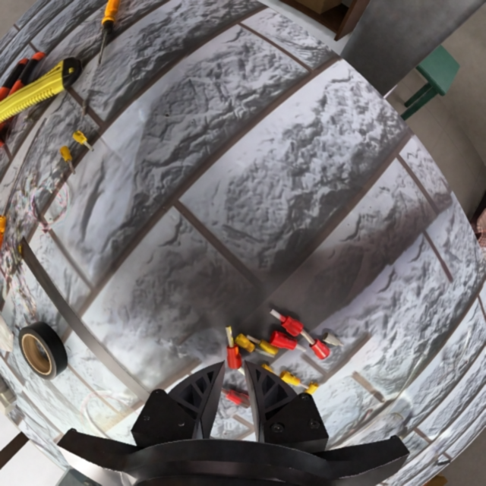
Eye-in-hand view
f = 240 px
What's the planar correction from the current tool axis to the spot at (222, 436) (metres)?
Left: 0.013 metres and down: 0.099 metres
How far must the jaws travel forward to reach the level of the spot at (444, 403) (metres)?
0.010 metres
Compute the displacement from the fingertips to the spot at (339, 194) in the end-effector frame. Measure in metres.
Right: 0.075 metres, up: 0.117 metres and forward: 0.010 metres
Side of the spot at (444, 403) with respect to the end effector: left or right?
Right
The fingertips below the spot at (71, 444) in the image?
No
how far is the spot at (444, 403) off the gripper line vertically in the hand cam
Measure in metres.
Down: 0.121 metres
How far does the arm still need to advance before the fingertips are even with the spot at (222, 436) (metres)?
0.010 metres
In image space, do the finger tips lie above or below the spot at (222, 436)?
Above
